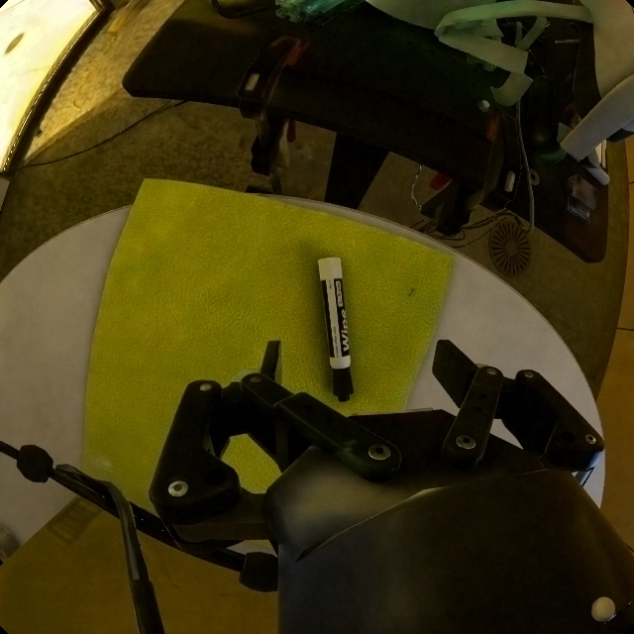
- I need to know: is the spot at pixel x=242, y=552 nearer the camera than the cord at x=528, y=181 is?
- no
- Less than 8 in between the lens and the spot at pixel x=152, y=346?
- no
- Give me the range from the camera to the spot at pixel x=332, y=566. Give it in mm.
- The spot at pixel x=332, y=566 sits about 36 mm away.
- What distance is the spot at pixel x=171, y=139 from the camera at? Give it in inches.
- I'd estimate 36.7 in.
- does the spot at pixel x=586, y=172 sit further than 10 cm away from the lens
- yes
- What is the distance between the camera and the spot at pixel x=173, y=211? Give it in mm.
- The depth is 252 mm.
